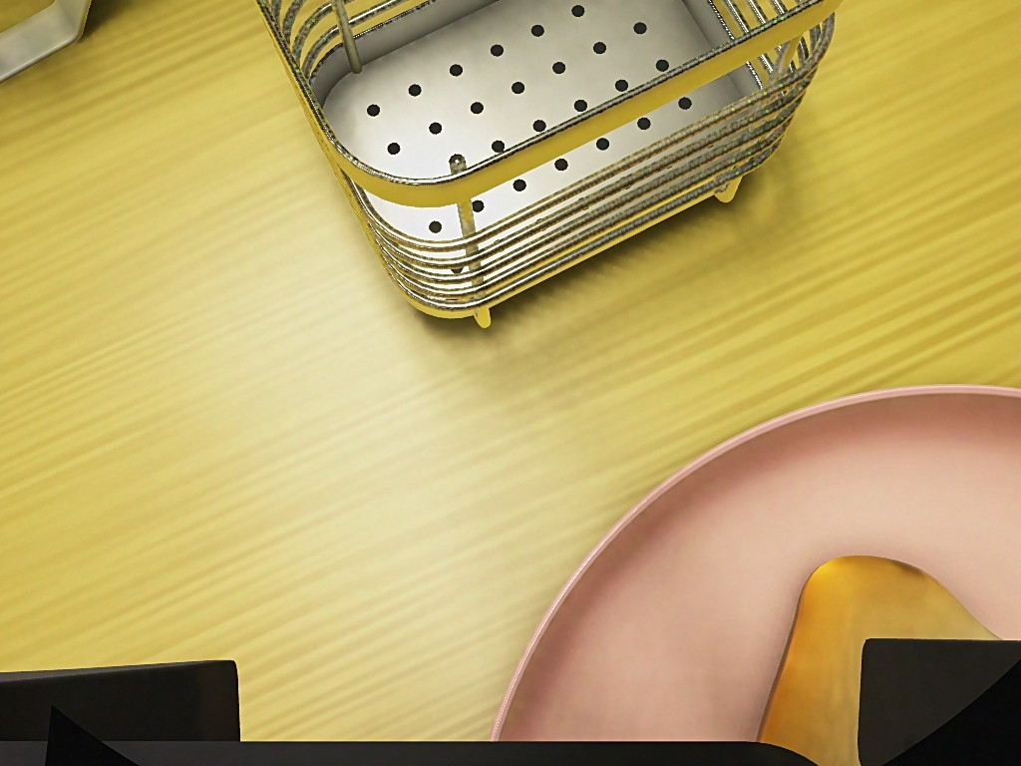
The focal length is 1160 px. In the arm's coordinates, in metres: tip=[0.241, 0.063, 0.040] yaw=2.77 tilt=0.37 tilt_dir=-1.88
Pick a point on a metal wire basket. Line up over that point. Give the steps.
Metal wire basket: pixel (590, 112)
Spot straight below the gripper: (543, 672)
Gap right in the picture ≈ 0.007 m
Gap up in the picture ≈ 0.091 m
Picture right, in the arm's axes = (cos(yaw), sin(yaw)) = (cos(2.77), sin(2.77)) = (-0.932, 0.363)
Picture up, in the arm's axes = (-sin(yaw), cos(yaw)) = (-0.363, -0.932)
Move = gap right * picture right + gap up * picture up = 0.007 * (-0.932, 0.363) + 0.091 * (-0.363, -0.932) = (-0.040, -0.082) m
Target = tip + move = (0.241, 0.063) + (-0.040, -0.082) = (0.201, -0.019) m
Distance to move = sqrt((-0.040)^2 + (-0.082)^2) = 0.091 m
Lined up before moving (within 0.02 m)? 0.091 >= 0.02, so no
